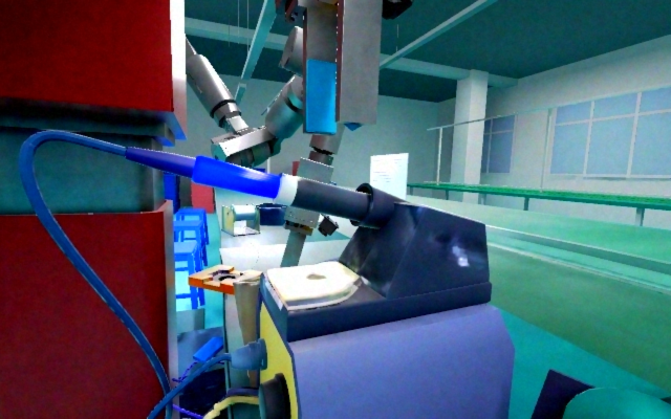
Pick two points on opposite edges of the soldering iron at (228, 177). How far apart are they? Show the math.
Actual span ≈ 13.3 cm
Opposite edges: (125, 154), (368, 208)
Span in the image = √((368 − 125)² + (208 − 154)²) = 249 px
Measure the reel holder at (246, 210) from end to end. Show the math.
Actual span ≈ 11.7 cm
Opposite edges: (221, 221), (259, 219)
Span in the image = √((259 − 221)² + (221 − 219)²) = 38 px
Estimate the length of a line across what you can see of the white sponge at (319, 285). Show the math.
Actual span ≈ 5.5 cm
Opposite edges: (274, 290), (361, 281)
Span in the image = √((361 − 274)² + (290 − 281)²) = 87 px
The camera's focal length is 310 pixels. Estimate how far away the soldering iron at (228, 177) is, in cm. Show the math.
Distance from the camera = focal length × actual span / span in the image = 310 × 13.3 / 249 = 16.6 cm
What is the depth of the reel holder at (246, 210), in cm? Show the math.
Distance from the camera = focal length × actual span / span in the image = 310 × 11.7 / 38 = 95.4 cm
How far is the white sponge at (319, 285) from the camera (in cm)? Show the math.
Distance from the camera = focal length × actual span / span in the image = 310 × 5.5 / 87 = 19.6 cm
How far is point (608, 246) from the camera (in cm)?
86.5
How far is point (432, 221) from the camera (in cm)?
19.1
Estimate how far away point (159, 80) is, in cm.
23.1
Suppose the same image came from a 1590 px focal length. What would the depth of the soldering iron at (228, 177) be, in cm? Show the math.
Distance from the camera = focal length × actual span / span in the image = 1590 × 13.3 / 249 = 84.9 cm
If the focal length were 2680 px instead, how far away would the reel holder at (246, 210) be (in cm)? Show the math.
Distance from the camera = focal length × actual span / span in the image = 2680 × 11.7 / 38 = 825.2 cm
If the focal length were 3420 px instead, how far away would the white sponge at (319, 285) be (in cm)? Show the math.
Distance from the camera = focal length × actual span / span in the image = 3420 × 5.5 / 87 = 216.2 cm
